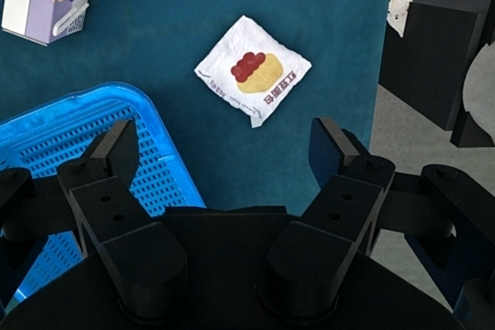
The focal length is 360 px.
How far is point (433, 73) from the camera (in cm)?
47.7
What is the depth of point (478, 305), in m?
0.071
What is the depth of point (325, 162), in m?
0.132
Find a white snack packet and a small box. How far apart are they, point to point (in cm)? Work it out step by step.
White snack packet: at (237, 68), depth ~ 39.2 cm
Small box: at (46, 10), depth ~ 31.1 cm
Difference across the image ~ 17.2 cm
Depth difference = 39.2 - 31.1 = 8.1 cm
Distance = sqrt(difference across the image**2 + depth difference**2) = sqrt(17.2**2 + 8.1**2) = 19.0 cm
